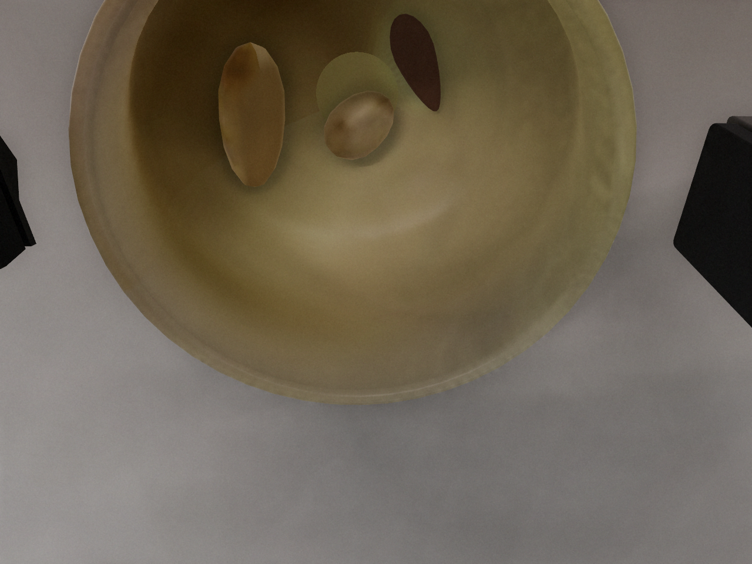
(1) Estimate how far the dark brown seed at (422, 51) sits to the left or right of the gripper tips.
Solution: 1 cm to the right.
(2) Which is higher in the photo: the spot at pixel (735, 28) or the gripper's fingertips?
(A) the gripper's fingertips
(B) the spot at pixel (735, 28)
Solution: B
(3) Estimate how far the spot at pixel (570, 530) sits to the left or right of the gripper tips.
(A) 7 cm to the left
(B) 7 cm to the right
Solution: B
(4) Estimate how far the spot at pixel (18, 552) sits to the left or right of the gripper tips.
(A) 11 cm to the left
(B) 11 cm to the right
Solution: A
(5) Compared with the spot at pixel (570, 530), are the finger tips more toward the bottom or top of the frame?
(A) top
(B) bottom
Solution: A
